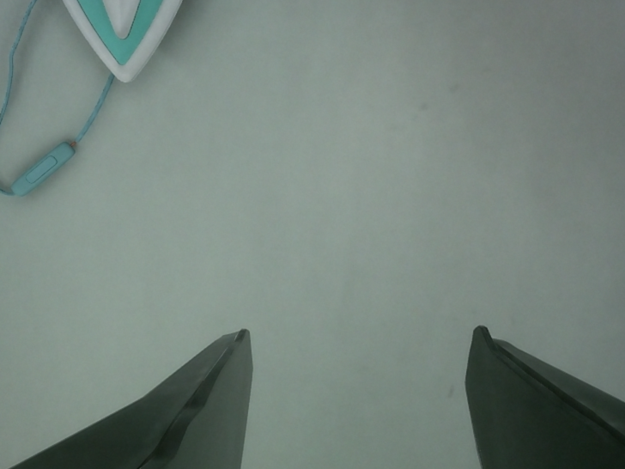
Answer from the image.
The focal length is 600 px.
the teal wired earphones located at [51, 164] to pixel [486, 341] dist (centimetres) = 18.9
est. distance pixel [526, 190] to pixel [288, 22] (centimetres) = 12.2
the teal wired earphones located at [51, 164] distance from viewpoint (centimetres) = 23.3
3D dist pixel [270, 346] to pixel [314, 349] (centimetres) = 1.9
